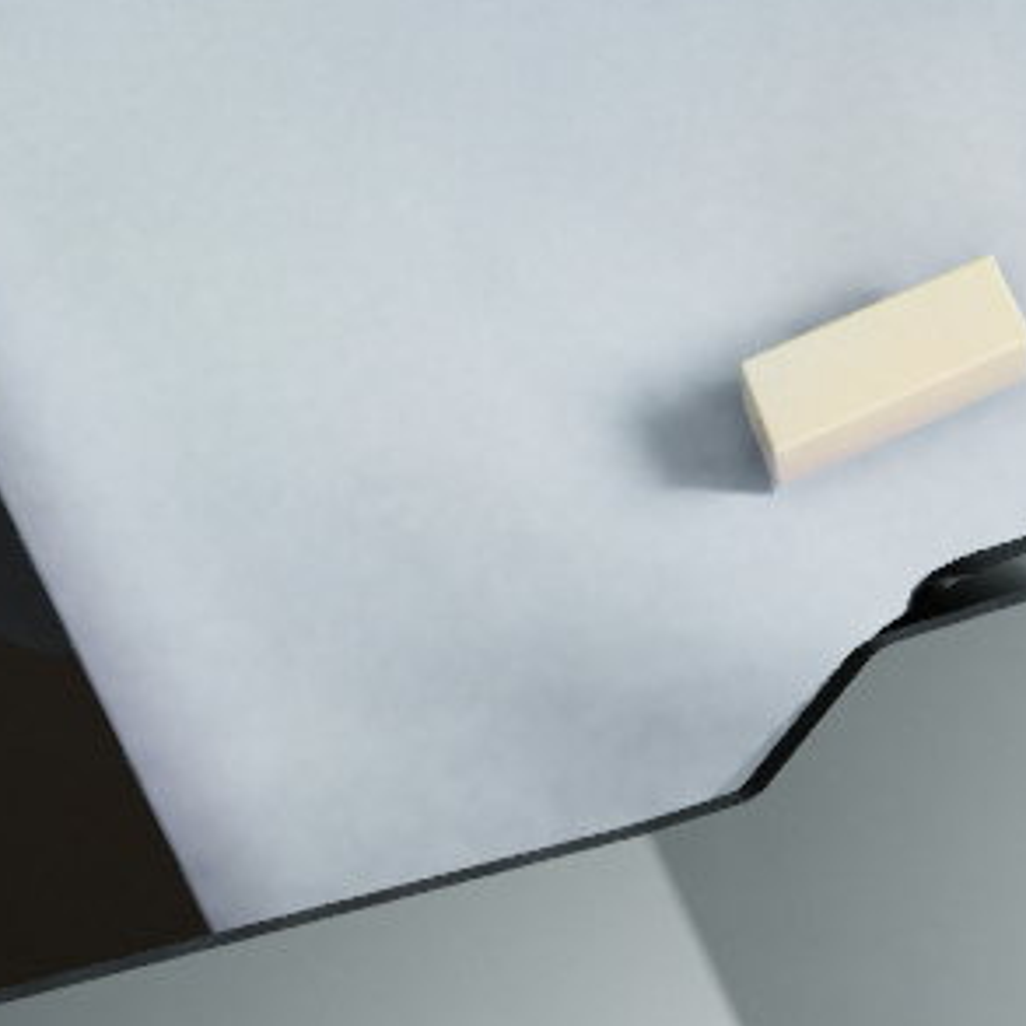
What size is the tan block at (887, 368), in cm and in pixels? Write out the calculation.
Real size ≈ 6.0 cm
Edge pixels: (753, 427), (1021, 311)
Apparent size = sqrt((1021 - 753)^2 + (427 - 311)^2) = 292 px
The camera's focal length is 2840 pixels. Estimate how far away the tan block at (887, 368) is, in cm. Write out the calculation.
Distance = focal length * real size / apparent size = 2840 * 6.0 / 292 = 58.4 cm
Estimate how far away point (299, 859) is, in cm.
61.2
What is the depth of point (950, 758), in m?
0.293
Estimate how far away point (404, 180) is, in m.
0.669
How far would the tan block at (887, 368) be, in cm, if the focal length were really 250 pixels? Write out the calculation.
Distance = focal length * real size / apparent size = 250 * 6.0 / 292 = 5.1 cm
